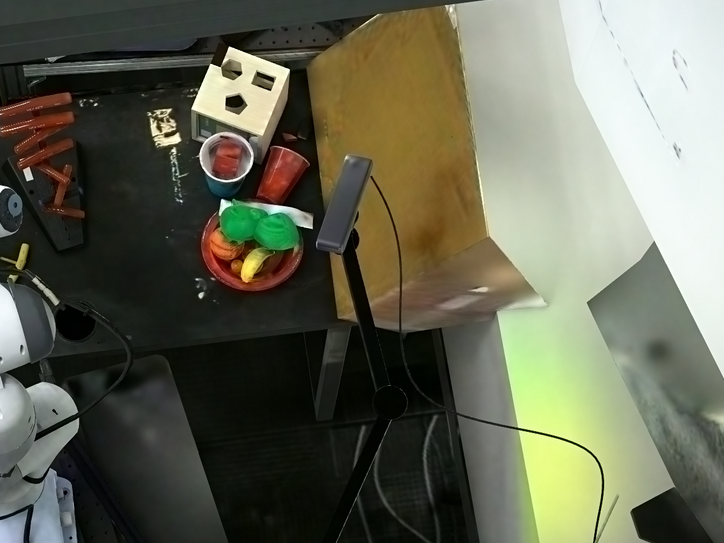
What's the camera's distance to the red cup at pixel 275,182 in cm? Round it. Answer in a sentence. The image puts the red cup at pixel 275,182 at a depth of 403 cm.
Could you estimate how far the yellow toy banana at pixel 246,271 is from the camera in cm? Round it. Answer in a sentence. The yellow toy banana at pixel 246,271 is at a depth of 396 cm.
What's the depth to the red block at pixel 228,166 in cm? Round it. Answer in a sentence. The distance between the lens and the red block at pixel 228,166 is 399 cm.
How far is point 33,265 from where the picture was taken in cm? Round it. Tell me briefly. The camera sees point 33,265 at a depth of 401 cm.
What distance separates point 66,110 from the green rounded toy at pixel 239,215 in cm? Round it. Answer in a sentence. The distance from point 66,110 to the green rounded toy at pixel 239,215 is 44 cm.
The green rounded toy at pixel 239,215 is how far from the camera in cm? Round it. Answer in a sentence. The z-distance from the camera to the green rounded toy at pixel 239,215 is 392 cm.
